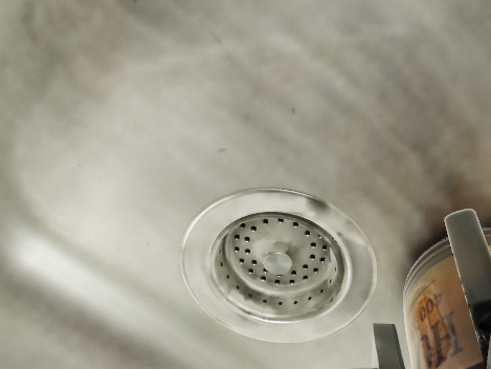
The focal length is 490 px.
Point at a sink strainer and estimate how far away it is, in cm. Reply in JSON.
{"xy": [268, 248], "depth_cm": 32.3}
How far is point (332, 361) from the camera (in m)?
0.34
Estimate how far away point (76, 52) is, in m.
0.23
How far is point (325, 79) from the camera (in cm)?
22.9
